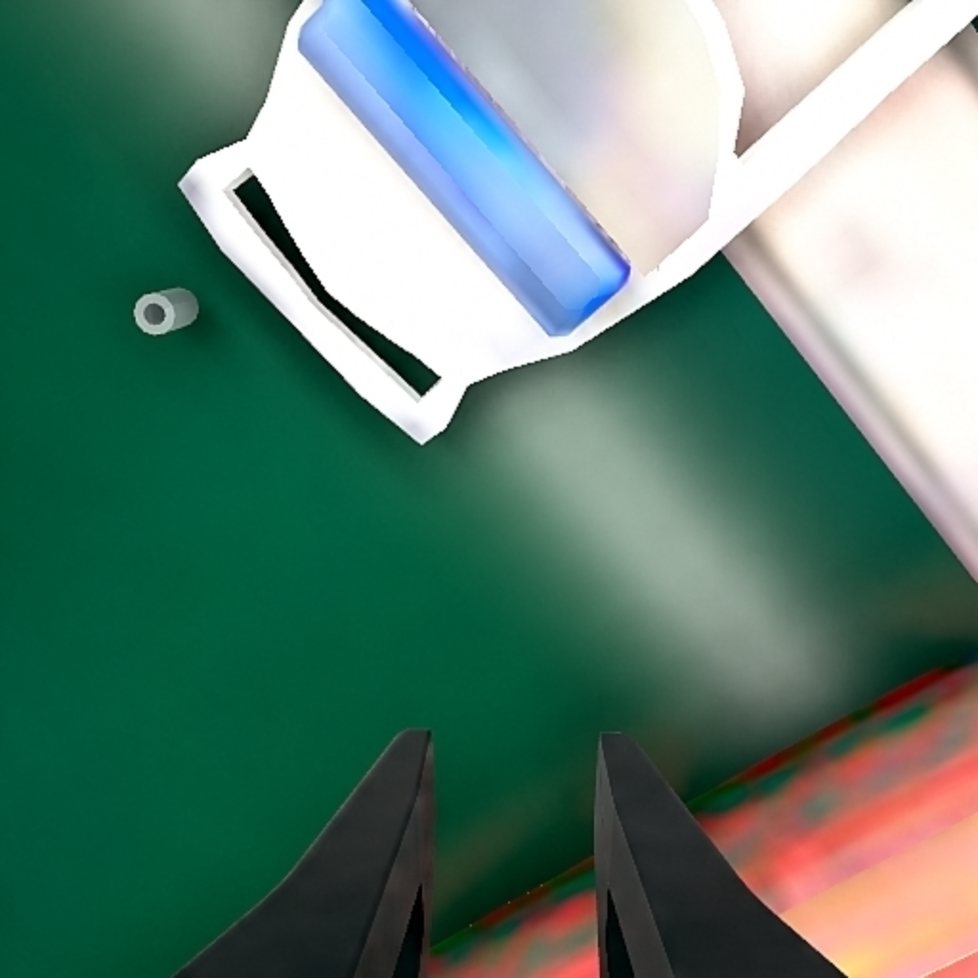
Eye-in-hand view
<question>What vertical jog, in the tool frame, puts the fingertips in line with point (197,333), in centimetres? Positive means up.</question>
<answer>2.6</answer>
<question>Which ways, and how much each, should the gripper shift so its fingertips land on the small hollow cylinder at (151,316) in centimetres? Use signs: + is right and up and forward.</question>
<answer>(-4.7, 3.1, 4.9)</answer>
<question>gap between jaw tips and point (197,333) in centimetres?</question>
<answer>7.6</answer>
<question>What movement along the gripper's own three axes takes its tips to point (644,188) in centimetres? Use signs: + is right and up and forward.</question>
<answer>(1.5, 4.8, 4.9)</answer>
